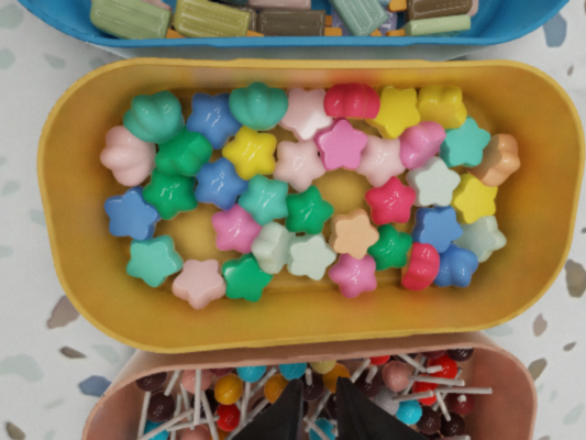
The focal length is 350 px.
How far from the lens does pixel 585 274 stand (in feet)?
0.614

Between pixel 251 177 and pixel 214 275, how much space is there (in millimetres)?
47

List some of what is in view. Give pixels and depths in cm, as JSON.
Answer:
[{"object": "star candy", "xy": [224, 193], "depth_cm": 14.6}]

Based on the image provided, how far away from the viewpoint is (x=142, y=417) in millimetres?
168

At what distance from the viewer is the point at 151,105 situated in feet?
0.435

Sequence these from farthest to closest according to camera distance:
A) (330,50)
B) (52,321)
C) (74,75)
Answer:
(52,321) → (74,75) → (330,50)

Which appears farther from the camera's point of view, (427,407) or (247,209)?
(427,407)

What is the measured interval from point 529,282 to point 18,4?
0.233 metres

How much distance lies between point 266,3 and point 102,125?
0.261ft

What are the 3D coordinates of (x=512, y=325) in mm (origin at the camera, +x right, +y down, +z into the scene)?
(122, 58, 191)

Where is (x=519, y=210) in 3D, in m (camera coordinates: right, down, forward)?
(0.102, -0.004, 0.155)

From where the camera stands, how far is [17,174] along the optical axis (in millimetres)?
154

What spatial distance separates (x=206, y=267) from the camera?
6.31 inches

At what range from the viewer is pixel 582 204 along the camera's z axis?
17.8cm

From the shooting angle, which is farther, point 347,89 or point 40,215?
point 40,215

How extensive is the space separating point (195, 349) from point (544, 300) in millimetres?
184

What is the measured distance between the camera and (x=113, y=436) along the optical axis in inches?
6.16

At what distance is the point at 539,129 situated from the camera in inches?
5.44
